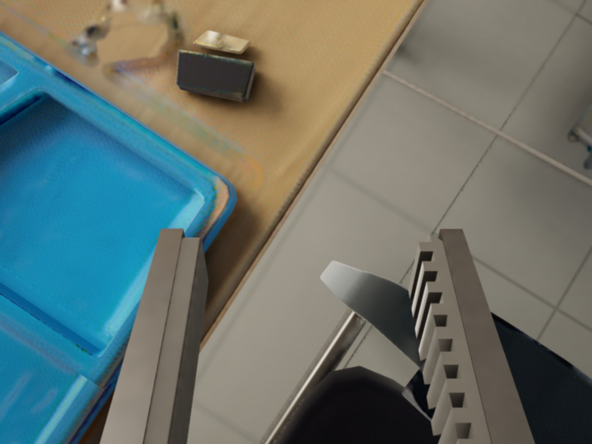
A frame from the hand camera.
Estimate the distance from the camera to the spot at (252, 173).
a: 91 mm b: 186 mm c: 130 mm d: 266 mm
c
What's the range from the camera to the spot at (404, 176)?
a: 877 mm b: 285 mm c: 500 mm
a
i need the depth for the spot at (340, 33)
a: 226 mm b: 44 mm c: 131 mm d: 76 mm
c
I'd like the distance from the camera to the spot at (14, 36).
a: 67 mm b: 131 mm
b
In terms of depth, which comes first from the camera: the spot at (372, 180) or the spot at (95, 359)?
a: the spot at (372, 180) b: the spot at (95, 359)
b
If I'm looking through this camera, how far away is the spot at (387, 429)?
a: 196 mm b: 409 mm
b
